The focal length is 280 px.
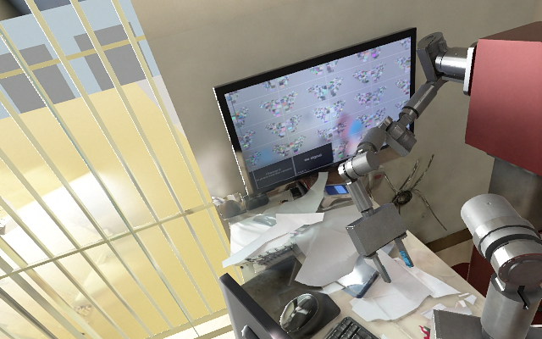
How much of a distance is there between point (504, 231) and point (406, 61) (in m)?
0.987

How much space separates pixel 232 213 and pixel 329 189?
406 millimetres

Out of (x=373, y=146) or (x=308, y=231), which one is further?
(x=308, y=231)

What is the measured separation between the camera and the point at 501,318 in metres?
0.318

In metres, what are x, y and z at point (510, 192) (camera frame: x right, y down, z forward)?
(0.652, 0.064, 0.767)

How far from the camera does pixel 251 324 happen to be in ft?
1.380

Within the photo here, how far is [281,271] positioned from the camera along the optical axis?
34.54 inches

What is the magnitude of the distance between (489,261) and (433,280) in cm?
49.7

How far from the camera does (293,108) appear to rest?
3.432 feet

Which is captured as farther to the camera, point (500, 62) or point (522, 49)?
point (500, 62)

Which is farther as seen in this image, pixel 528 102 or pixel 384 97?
pixel 384 97

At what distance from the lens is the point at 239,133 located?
1.021m

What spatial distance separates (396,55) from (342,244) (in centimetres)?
75.2

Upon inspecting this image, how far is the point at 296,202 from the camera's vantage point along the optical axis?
3.657 ft

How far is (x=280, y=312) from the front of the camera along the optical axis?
76.2 cm

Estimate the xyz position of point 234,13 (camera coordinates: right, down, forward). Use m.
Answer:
(-0.122, -0.517, 0.935)

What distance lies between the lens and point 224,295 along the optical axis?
487 millimetres
